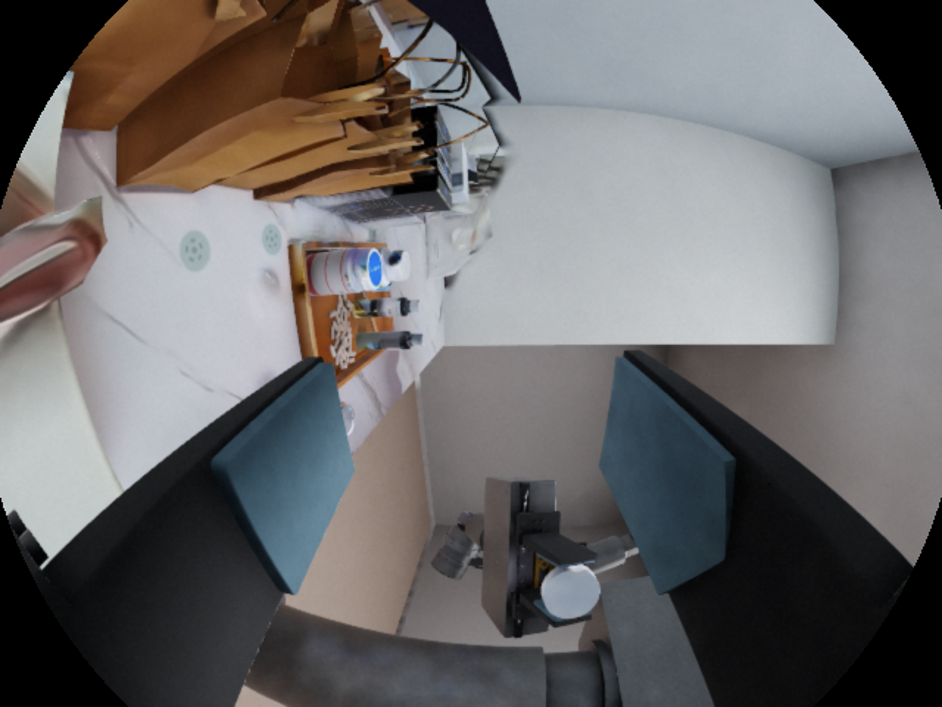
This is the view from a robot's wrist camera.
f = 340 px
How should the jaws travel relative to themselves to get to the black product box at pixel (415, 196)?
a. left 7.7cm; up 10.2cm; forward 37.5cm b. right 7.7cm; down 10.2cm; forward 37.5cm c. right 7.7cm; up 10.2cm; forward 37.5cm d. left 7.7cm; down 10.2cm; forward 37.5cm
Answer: a
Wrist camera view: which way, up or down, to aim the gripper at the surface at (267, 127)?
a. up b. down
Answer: a
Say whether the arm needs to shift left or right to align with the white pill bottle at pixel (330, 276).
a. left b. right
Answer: a
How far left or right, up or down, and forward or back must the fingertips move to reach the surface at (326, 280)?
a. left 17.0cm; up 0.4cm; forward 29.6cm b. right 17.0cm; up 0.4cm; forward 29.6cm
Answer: a
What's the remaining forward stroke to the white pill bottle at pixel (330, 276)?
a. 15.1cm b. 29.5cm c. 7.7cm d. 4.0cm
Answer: b
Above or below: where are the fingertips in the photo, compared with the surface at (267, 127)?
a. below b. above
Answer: a
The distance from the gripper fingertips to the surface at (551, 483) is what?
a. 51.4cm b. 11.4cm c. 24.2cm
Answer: c
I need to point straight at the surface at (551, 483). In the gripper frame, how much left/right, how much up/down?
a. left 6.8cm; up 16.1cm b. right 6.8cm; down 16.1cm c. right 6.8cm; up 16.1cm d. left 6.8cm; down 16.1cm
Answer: b
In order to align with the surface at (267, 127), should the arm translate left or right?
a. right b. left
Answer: b
